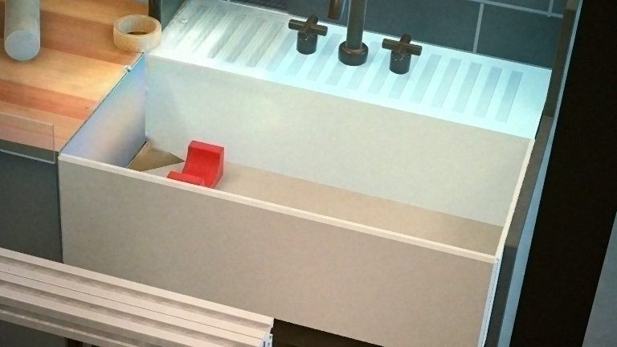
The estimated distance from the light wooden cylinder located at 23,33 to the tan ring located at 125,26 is 98 mm.
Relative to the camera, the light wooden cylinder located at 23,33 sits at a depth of 1067 mm.
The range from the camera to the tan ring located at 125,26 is 1127 mm.
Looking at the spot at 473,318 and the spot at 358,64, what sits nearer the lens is the spot at 473,318.
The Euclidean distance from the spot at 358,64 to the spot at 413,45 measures 51 mm.
